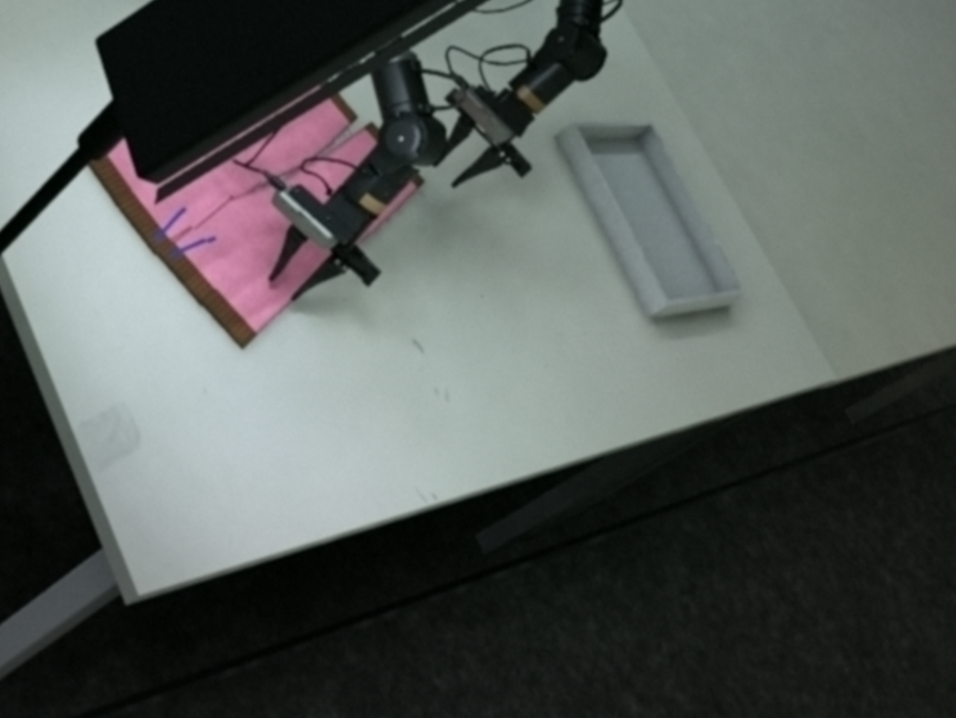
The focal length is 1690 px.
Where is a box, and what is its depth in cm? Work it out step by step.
Position in the image: (624, 172)
Edge pixels: (597, 122), (699, 310)
Span in pixels = sqrt((699 - 597)**2 + (310 - 122)**2) = 214 px
Real span ~ 31.4 cm
Distance from the camera = focal length * real span / span in pixels = 1690 * 31.4 / 214 = 248.0 cm
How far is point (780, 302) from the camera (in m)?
2.635
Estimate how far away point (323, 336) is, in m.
1.977
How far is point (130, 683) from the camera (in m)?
2.458
